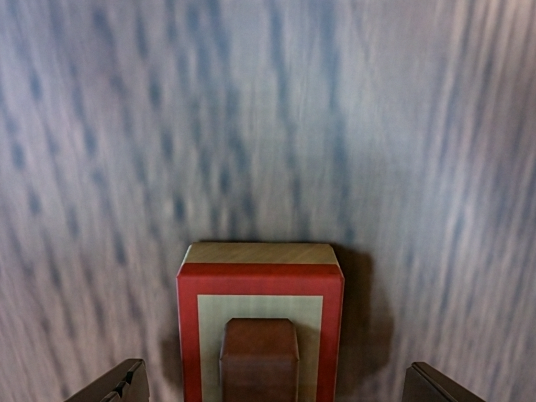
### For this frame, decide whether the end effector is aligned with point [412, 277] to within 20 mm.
No.

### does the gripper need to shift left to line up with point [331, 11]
No.

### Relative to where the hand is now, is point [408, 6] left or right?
Right.

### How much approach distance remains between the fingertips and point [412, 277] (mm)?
10 mm.

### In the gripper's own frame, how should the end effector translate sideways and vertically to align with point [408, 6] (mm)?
24 mm right, 78 mm up.

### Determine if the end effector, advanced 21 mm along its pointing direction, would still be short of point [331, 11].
No.

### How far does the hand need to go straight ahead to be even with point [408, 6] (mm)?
11 mm.

